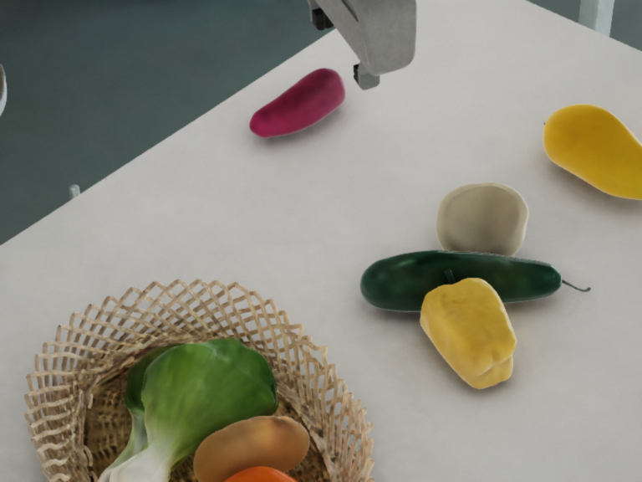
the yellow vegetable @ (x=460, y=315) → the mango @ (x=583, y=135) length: 0.27 m
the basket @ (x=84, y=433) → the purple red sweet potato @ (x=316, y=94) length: 0.45 m
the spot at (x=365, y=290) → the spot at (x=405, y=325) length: 0.05 m
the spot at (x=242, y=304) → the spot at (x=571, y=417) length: 0.30 m
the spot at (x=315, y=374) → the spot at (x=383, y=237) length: 0.24 m
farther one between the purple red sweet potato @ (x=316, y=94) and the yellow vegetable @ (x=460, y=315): the purple red sweet potato
